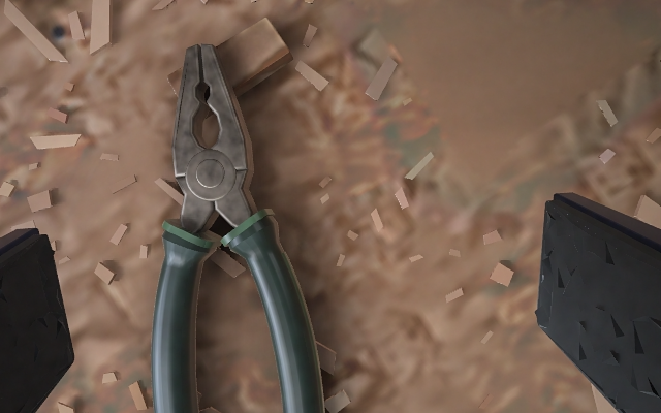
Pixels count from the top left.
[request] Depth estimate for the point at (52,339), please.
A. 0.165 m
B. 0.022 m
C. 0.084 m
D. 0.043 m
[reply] C. 0.084 m
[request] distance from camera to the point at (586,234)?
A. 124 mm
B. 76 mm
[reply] B. 76 mm
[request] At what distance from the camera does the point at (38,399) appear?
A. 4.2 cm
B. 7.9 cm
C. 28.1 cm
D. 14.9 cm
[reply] B. 7.9 cm
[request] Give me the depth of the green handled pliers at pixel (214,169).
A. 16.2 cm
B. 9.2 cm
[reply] A. 16.2 cm
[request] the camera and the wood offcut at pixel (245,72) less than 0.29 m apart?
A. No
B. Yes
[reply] B. Yes
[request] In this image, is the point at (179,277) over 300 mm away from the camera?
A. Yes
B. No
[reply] B. No
